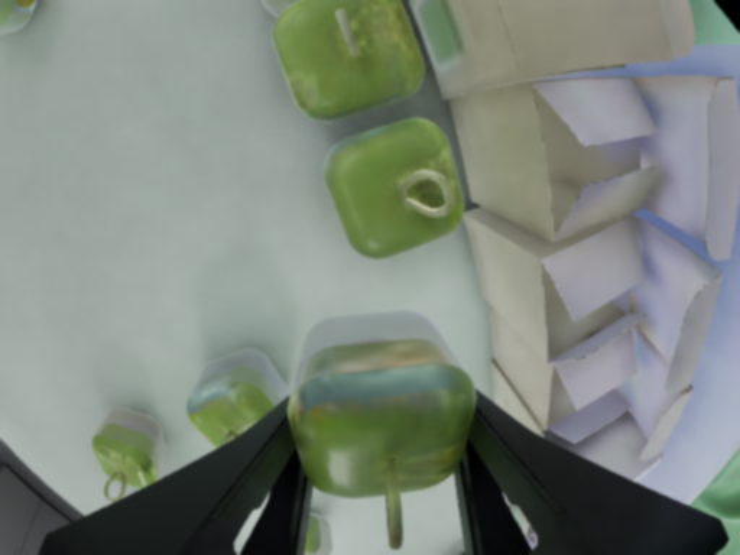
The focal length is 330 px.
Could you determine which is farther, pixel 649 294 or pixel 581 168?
pixel 581 168

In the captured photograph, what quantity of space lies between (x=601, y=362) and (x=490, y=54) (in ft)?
0.423

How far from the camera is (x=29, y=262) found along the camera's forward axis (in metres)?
0.126

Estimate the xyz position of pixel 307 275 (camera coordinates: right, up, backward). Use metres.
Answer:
(-0.031, 0.001, -0.159)

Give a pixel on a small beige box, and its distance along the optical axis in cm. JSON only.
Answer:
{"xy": [655, 270], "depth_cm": 9.1}

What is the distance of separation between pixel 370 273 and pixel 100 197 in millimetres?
147

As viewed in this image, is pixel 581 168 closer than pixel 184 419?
Yes

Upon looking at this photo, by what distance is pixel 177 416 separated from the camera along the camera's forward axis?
0.605ft

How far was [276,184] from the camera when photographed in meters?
0.139

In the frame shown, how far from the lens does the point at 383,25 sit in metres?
0.082

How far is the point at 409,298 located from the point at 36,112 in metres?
0.237

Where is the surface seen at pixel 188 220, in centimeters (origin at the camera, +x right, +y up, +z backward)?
(-8.6, 2.7, -13.8)

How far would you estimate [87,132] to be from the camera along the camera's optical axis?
0.110 meters

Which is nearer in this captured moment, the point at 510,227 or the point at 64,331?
the point at 510,227

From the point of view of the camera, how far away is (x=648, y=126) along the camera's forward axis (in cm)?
7.1

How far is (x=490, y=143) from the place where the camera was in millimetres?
114

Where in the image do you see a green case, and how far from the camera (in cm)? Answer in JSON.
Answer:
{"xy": [382, 175], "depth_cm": 10.2}

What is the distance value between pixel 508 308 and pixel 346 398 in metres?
0.106

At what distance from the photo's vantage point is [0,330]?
0.136 meters
